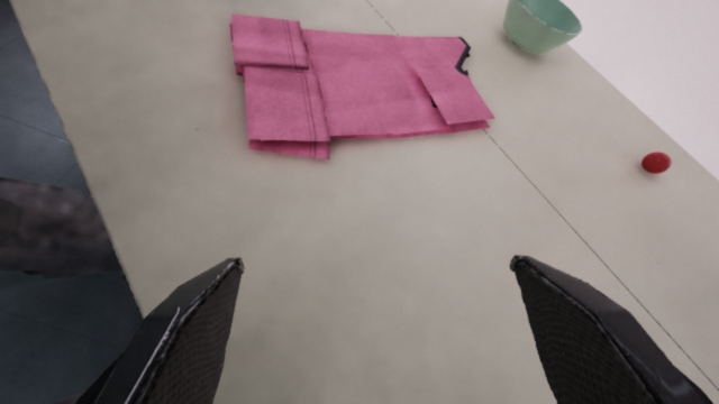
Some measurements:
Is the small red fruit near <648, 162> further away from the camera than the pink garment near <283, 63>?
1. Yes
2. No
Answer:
1
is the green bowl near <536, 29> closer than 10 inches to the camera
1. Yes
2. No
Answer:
2
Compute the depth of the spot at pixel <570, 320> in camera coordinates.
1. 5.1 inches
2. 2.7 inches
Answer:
2
